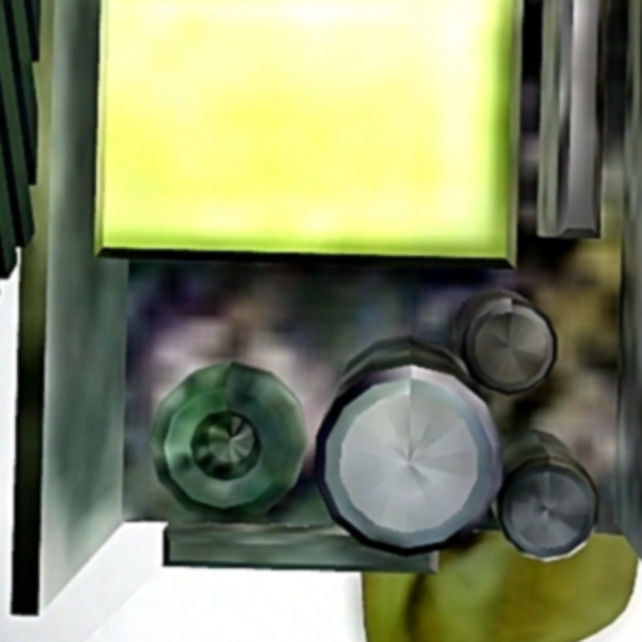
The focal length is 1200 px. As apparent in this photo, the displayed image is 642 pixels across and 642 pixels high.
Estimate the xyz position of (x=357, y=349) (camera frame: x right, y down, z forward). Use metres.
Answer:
(0.003, 0.002, 0.110)

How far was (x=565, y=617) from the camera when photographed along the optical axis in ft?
1.269

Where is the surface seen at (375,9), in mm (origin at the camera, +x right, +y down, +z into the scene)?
(4, -22, 83)

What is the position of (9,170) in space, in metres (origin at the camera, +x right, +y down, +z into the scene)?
(-0.021, -0.010, 0.081)

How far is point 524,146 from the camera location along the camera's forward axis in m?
0.107

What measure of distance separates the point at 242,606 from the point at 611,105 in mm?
289

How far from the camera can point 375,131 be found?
0.084 meters

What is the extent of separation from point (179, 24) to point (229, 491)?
0.041 meters

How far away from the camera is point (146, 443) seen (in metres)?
0.112

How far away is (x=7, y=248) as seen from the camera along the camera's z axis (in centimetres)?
8.1

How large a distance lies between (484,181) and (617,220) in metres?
0.028

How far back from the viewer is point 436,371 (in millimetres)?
87

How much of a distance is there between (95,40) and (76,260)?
0.018 m

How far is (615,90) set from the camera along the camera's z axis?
0.106 m

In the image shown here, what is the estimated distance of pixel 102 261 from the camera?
0.103 meters

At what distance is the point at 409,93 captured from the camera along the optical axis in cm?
8.3

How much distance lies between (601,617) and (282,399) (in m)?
0.314
